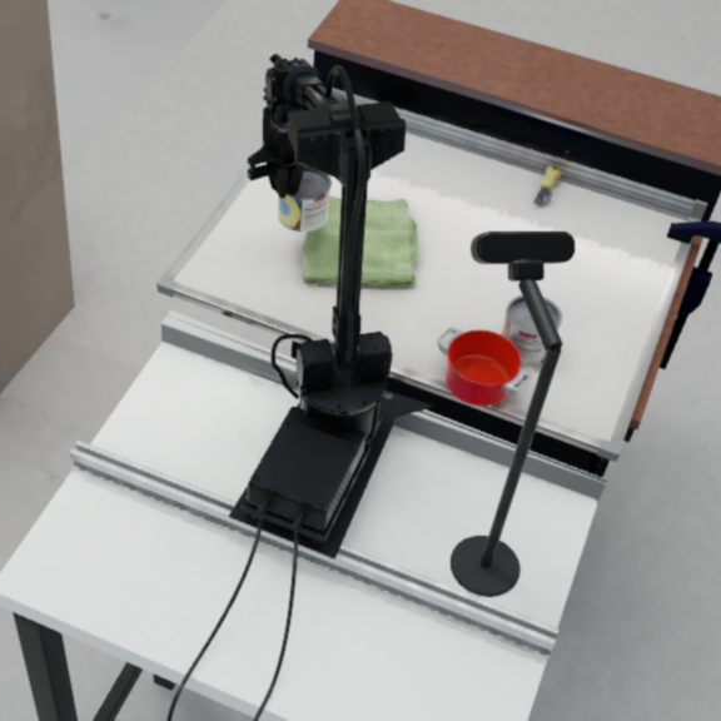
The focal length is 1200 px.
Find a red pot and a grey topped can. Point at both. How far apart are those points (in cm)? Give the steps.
Red pot: at (492, 378), depth ≈ 145.9 cm
Grey topped can: at (297, 212), depth ≈ 150.8 cm
Difference across the image ≈ 31.4 cm
Depth difference = 150.8 − 145.9 = 4.9 cm
Total distance = √(difference across the image² + depth difference²) = √(31.4² + 4.9²) = 31.8 cm
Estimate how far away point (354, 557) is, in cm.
128.1
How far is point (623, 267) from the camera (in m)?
1.604
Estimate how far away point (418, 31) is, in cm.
178.1
